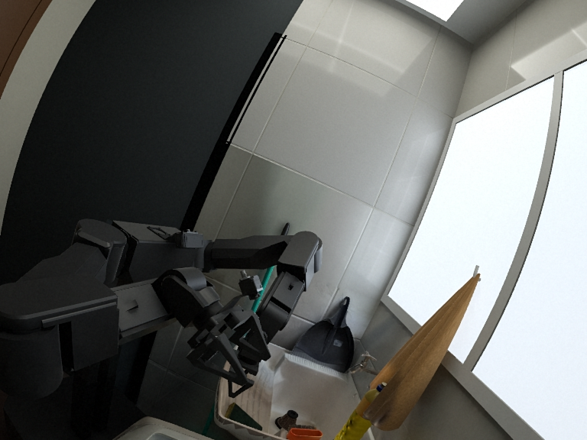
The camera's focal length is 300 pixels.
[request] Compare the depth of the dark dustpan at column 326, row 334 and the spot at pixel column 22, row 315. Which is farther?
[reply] dark dustpan at column 326, row 334
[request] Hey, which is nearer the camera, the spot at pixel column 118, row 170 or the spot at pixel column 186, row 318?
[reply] spot at pixel column 186, row 318
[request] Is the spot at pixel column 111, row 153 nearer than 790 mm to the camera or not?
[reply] no
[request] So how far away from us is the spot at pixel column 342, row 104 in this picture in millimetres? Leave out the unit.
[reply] 1168
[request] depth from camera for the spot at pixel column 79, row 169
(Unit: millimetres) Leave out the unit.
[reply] 1175
